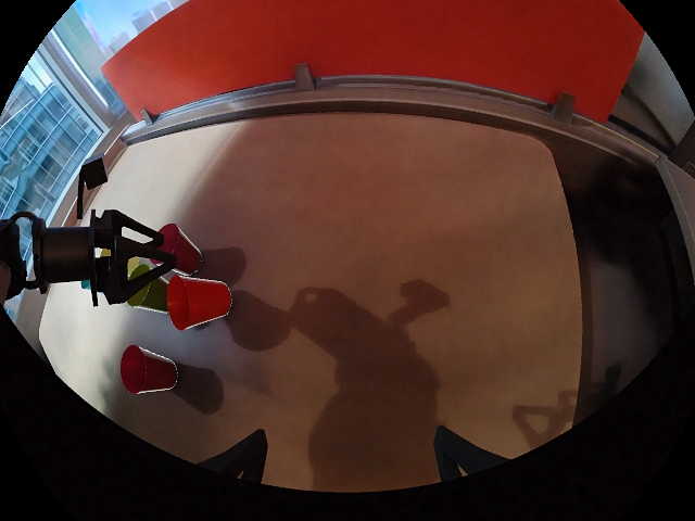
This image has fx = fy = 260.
Q1. Is point (514, 419) nearer the camera than point (289, 203) is?
A1. yes

Q2. Is the red cup at (204, 303) nearer the camera than point (636, 239) is?
A2. yes

Q3. Is point (199, 437) nearer the camera than point (629, 291) is?
A3. yes

Q4. Is point (144, 232) nearer the camera than the crimson cup at (142, 371) is?
A4. yes

Q5. From this vantage point, how far off is point (567, 331)?
A5. 27.4 centimeters

Q6. How far is it from the red cup at (204, 303) over to the crimson cup at (142, 371)?
A6. 20.2 centimeters

